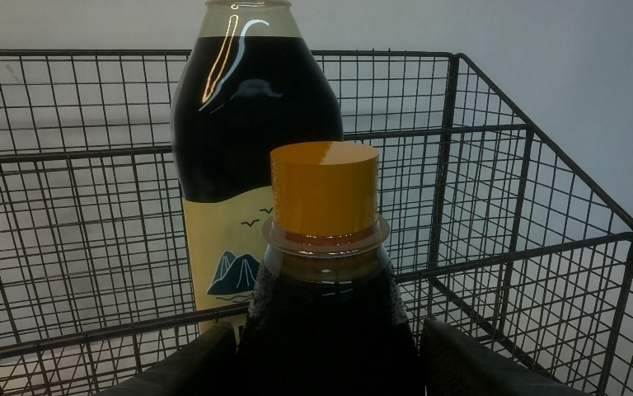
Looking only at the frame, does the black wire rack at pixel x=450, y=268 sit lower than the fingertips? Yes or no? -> No
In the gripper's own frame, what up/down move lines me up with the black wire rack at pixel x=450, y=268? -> Up: 0.5 in
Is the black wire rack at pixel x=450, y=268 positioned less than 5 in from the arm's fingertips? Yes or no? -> Yes
